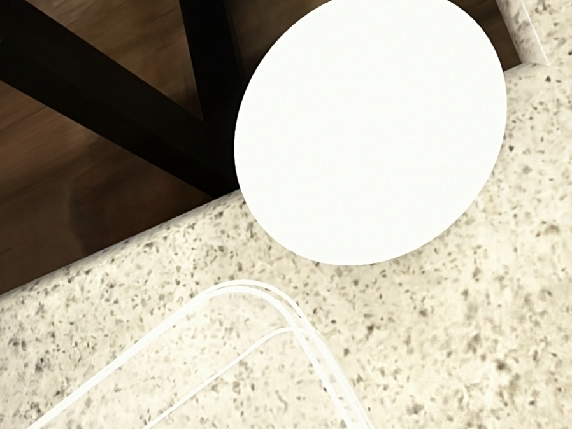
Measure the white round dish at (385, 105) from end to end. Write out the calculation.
True size: about 12.9 cm
Opposite edges: (265, 231), (475, 22)
Apparent size = sqrt((475 - 265)^2 + (231 - 22)^2) = 296 px
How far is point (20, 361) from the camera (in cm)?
54.4
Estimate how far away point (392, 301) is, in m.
0.455
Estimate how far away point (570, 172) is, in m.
0.435
